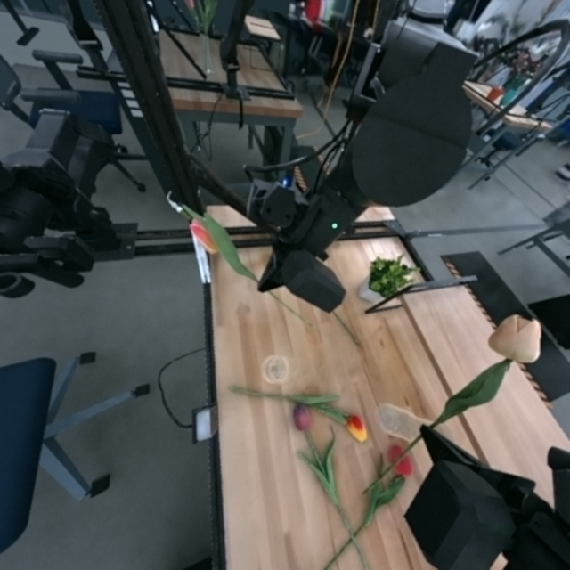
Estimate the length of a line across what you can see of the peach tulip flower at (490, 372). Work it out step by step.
Actual span ~ 13.1 cm
Edges: (453, 416), (536, 320)
Apparent span = sqrt((536 - 453)**2 + (416 - 320)**2) = 127 px
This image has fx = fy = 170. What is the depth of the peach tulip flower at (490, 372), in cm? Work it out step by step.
Distance = focal length * actual span / apparent span = 170 * 13.1 / 127 = 17.5 cm
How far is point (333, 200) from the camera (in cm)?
17.0
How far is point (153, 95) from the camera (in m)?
0.223
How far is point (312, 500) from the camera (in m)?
0.325
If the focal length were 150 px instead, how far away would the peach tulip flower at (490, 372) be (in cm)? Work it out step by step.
Distance = focal length * actual span / apparent span = 150 * 13.1 / 127 = 15.5 cm
